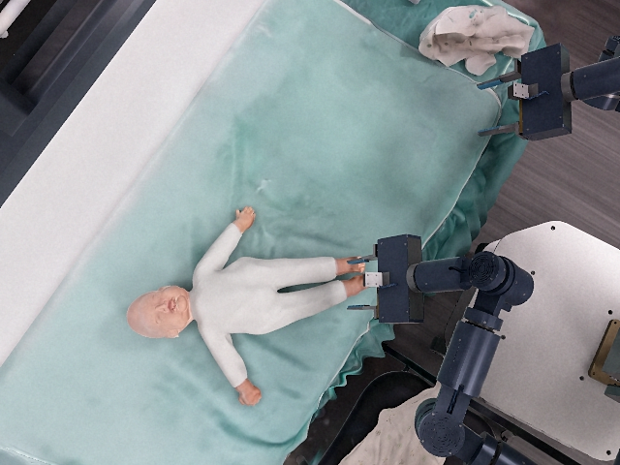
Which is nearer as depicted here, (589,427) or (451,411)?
(451,411)

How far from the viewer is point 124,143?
1.196 metres

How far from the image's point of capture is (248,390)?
1202 mm

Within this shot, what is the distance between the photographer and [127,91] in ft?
3.568

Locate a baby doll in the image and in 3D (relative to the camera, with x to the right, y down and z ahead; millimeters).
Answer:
[232,287], at (-159, 113, 1172)

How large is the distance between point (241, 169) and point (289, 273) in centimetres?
28.3

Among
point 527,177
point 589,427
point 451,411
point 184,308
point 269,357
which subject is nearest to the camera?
point 451,411

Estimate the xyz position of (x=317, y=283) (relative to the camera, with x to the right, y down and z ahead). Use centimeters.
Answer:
(1.6, 11.4, 127.2)

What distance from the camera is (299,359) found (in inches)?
48.89

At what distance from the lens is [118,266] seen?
127.6 cm

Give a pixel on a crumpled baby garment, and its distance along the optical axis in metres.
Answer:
(482, 38), 1.335 metres

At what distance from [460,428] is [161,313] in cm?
61.8

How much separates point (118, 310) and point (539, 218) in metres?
1.433

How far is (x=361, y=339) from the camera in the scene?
1439 mm

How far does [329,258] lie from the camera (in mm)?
1243

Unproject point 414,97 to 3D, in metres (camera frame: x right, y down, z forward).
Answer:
(0.248, -0.322, 1.351)

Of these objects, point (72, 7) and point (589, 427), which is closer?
point (72, 7)

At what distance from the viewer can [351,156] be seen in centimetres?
132.5

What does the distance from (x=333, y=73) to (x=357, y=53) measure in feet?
0.252
